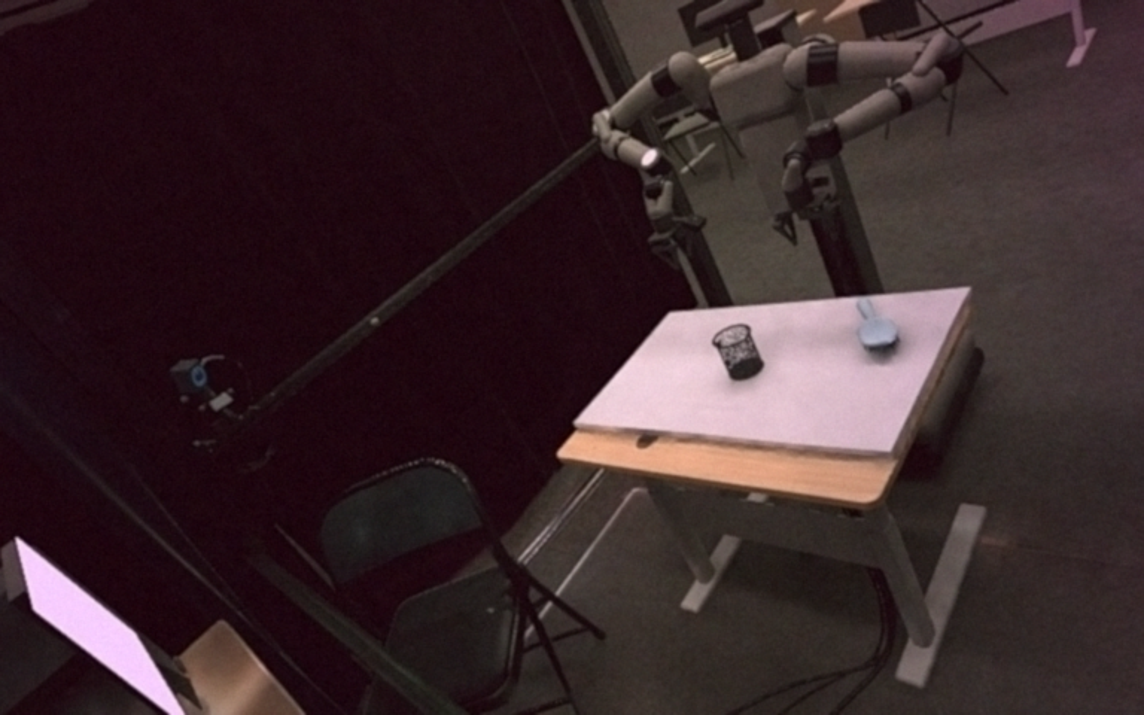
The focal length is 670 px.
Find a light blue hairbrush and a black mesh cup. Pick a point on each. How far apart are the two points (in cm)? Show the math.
Light blue hairbrush: at (879, 326), depth ≈ 134.6 cm
Black mesh cup: at (741, 368), depth ≈ 154.2 cm
Offset in the image plane ≈ 24.6 cm
Depth offset = 154.2 − 134.6 = 19.6 cm
Straight-line distance = √(offset in the image plane² + depth offset²) = √(24.6² + 19.6²) = 31.5 cm
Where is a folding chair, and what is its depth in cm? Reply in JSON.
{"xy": [431, 498], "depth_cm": 164.5}
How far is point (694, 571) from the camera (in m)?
1.859
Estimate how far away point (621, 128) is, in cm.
184.0
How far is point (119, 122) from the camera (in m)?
1.736
